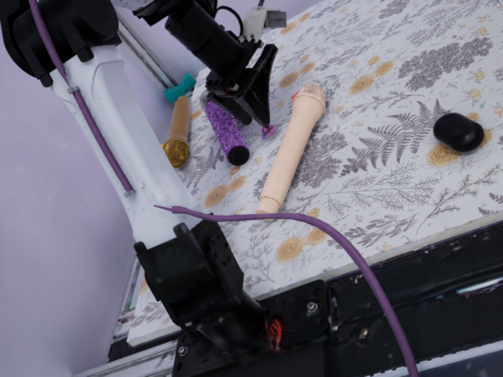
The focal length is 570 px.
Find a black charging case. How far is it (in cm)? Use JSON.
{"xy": [462, 130], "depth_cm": 63.3}
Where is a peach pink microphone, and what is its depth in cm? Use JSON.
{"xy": [298, 128], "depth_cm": 81.5}
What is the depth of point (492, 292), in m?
0.506
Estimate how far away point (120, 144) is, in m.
0.538
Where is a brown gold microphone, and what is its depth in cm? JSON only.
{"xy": [180, 154], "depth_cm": 99.5}
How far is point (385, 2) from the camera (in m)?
0.994
